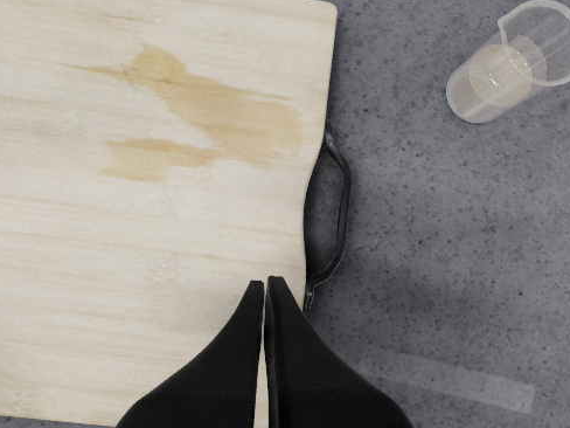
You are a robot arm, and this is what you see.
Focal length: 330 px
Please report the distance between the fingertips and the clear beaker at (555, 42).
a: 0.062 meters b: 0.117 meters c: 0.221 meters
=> c
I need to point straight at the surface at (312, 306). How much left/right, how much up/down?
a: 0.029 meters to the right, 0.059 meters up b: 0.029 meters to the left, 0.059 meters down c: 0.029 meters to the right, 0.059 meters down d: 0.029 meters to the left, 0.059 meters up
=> c
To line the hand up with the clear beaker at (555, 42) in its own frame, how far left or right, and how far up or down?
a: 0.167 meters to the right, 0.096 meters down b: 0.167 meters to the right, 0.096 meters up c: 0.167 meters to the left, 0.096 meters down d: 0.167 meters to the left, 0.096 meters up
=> b
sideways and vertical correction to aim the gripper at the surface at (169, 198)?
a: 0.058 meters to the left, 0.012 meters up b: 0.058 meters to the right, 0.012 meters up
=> a
